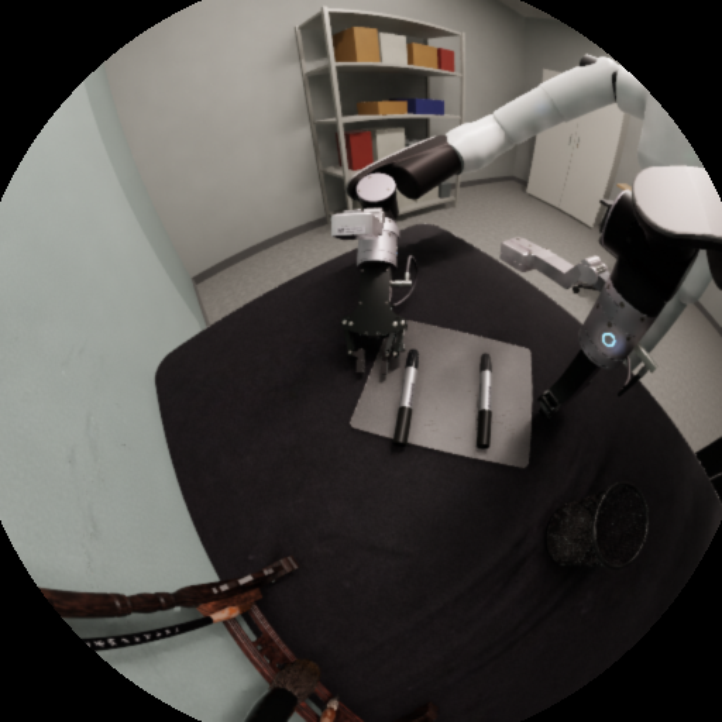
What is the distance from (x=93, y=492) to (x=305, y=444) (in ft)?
0.83

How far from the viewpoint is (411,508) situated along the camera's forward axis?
26.9 centimetres

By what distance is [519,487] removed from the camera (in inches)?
10.38

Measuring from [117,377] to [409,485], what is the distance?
0.43m

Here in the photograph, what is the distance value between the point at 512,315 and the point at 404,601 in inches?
17.94

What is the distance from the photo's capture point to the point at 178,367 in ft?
1.37

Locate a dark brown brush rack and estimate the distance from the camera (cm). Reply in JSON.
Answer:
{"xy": [215, 602], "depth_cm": 12.9}

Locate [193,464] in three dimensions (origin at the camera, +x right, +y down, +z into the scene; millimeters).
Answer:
(-234, 145, 312)

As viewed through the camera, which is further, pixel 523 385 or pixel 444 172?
pixel 444 172

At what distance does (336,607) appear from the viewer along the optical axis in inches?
8.11

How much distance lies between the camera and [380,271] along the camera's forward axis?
1.190 ft

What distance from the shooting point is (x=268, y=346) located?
1.394ft

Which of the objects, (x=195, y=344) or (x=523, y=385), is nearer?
(x=523, y=385)

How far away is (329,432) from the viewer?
33.2 cm

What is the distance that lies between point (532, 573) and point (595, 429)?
0.732 feet

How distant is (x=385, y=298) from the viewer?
1.176 feet

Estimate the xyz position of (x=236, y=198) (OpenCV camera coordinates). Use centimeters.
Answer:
(-92.7, -120.9, 162.0)

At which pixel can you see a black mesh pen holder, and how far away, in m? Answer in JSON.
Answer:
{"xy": [557, 526], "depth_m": 0.219}

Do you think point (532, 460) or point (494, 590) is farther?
point (532, 460)

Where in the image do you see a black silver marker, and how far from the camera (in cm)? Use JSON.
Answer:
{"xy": [485, 419], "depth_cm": 29.9}
